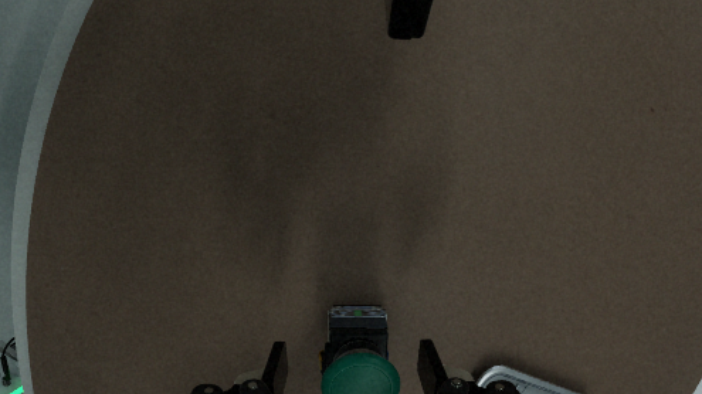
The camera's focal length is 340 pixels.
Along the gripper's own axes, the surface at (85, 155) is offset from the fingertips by 0.208 m left, 0.119 m up and 0.055 m forward.
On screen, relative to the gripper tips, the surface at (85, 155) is higher.
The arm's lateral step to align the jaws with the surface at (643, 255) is 0.261 m right.
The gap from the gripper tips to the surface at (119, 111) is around 0.234 m.
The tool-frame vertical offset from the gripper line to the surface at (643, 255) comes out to 0.038 m up.
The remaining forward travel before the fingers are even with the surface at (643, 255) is 0.048 m.
